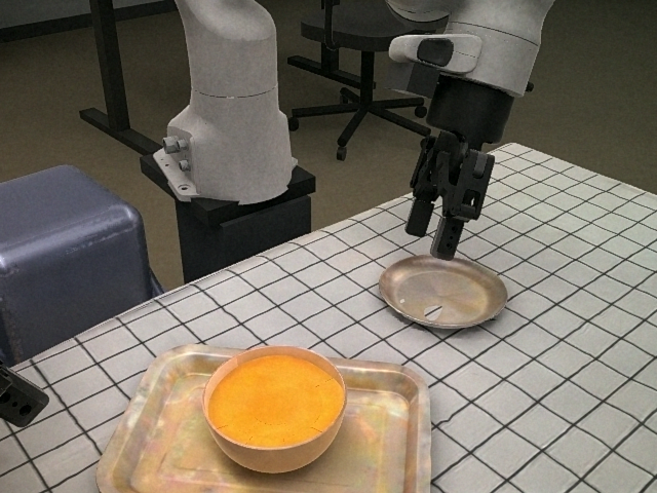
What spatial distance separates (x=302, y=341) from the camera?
2.374 ft

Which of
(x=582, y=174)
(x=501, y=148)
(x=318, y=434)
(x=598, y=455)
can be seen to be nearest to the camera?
(x=318, y=434)

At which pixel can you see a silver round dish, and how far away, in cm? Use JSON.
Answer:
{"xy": [420, 279], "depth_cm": 81.9}

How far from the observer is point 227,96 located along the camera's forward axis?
0.877 metres

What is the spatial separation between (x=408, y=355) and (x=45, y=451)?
33.8 cm

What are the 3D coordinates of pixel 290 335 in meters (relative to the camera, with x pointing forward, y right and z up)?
(0.732, -0.039, -0.090)

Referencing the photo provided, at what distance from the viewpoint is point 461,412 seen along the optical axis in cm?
64.1

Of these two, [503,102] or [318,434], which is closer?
[318,434]

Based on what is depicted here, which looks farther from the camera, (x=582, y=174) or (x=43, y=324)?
(x=582, y=174)

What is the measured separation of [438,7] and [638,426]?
0.421 m

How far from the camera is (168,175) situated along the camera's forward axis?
39.02 inches

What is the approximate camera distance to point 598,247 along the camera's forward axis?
887 millimetres

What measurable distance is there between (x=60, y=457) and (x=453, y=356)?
36.9cm

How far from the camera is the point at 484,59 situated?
0.636m

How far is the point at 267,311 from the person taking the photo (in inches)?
30.17

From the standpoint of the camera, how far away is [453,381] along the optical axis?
676 millimetres

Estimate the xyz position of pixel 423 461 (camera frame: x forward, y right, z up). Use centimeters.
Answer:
(57.0, 7.5, -17.0)

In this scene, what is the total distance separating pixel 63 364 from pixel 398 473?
33.9cm
